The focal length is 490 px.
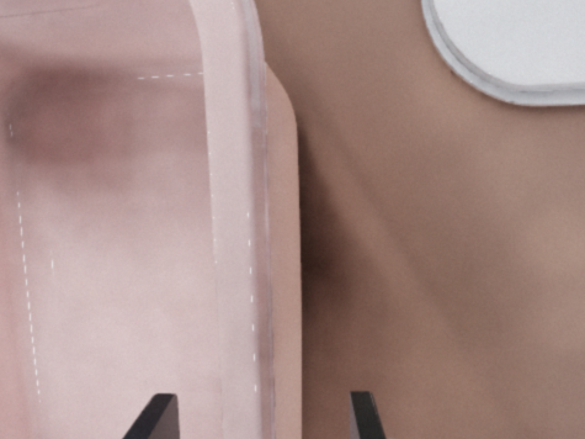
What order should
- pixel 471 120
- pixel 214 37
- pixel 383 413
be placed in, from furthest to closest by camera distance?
1. pixel 383 413
2. pixel 471 120
3. pixel 214 37

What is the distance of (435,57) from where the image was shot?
24.9 cm

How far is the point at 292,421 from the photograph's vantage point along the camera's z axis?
0.23 m

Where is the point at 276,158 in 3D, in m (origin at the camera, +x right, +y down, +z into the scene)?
(-0.006, -0.024, 0.201)

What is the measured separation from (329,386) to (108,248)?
0.524 ft

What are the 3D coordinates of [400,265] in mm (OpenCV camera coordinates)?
(59, 25, 262)

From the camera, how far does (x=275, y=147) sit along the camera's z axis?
0.655 feet

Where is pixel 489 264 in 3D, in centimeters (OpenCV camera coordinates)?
(10.2, 2.4, 25.0)

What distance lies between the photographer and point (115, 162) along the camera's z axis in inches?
11.72

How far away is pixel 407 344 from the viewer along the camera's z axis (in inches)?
10.40

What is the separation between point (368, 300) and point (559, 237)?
10.0 centimetres

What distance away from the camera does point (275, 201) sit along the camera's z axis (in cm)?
19.8

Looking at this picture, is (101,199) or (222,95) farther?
(101,199)

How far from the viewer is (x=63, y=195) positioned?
310mm

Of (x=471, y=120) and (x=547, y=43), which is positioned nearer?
(x=547, y=43)

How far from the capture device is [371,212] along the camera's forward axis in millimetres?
263

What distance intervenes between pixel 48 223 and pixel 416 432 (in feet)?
0.85

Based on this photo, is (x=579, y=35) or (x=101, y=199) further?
(x=101, y=199)

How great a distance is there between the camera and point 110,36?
0.24 metres

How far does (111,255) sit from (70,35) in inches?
4.98

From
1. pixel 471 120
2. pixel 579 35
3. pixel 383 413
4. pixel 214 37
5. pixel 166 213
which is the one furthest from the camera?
pixel 166 213

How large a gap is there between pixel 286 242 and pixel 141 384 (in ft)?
0.53

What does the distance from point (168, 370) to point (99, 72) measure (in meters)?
0.18
